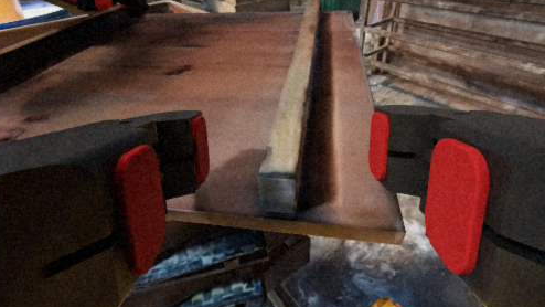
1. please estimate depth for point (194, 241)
~48.0 cm.
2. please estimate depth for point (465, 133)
~7.4 cm.
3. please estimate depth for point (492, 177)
~6.1 cm.
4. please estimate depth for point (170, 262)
~46.1 cm.
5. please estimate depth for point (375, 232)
~15.4 cm.
